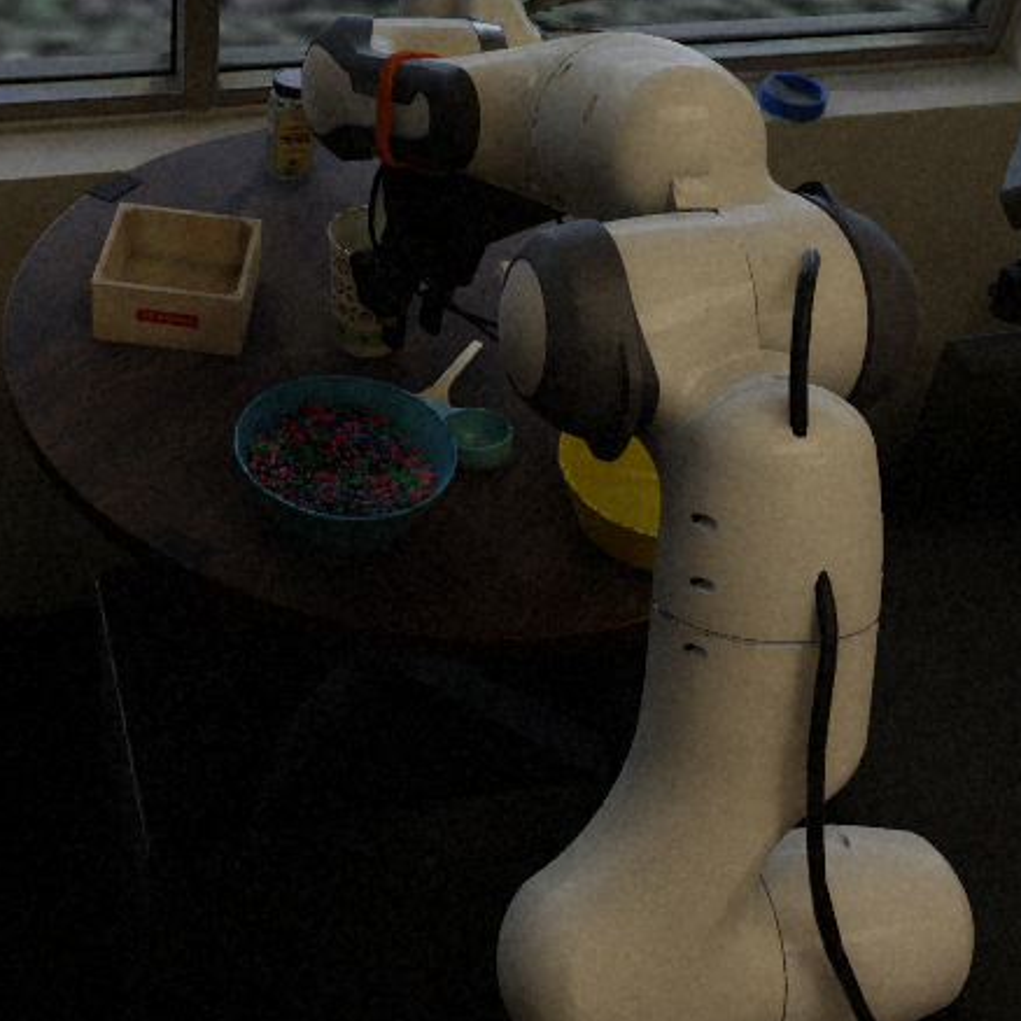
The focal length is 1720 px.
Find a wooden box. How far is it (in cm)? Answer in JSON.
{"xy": [203, 299], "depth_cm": 148.0}
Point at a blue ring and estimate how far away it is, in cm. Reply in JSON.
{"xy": [763, 99], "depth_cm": 239.7}
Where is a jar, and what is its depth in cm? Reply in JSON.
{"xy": [287, 131], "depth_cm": 171.6}
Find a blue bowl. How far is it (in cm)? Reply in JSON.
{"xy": [444, 458], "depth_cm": 136.2}
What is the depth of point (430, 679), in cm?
180.9
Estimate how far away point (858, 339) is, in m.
0.86
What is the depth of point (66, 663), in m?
2.60
